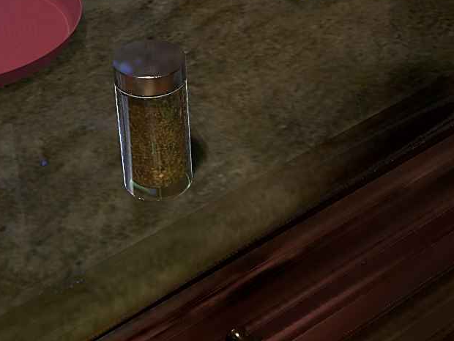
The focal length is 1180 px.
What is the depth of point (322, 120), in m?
0.799
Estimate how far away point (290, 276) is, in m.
0.812
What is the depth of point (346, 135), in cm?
78.5
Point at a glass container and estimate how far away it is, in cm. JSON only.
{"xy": [163, 158], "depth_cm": 71.2}
